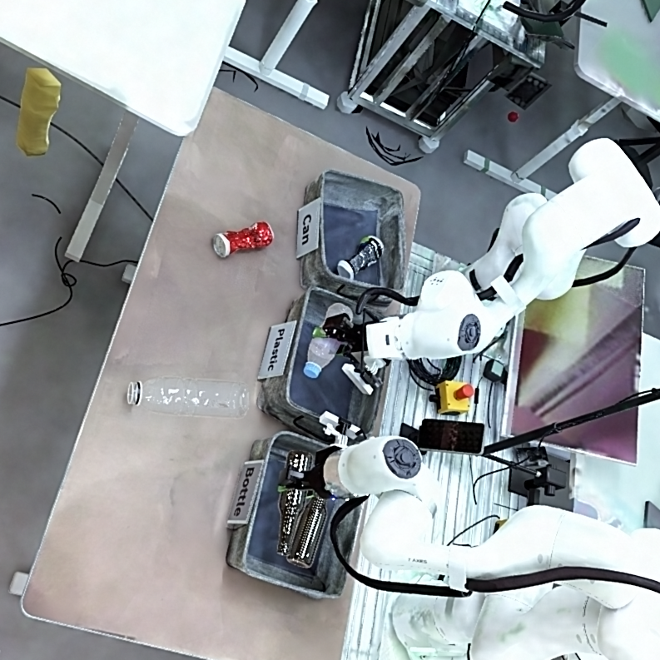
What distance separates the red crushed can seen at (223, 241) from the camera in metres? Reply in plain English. Approximately 1.72m.
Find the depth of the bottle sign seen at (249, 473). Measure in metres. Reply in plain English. That's 1.57m.
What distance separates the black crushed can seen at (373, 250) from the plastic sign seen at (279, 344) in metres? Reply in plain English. I'd say 0.35m.
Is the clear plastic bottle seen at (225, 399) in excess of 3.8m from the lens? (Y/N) N
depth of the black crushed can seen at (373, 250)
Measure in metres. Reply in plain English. It's 1.87m away.
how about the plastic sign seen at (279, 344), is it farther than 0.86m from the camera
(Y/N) Y
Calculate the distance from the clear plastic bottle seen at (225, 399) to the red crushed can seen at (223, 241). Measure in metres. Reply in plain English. Straight line: 0.36m.
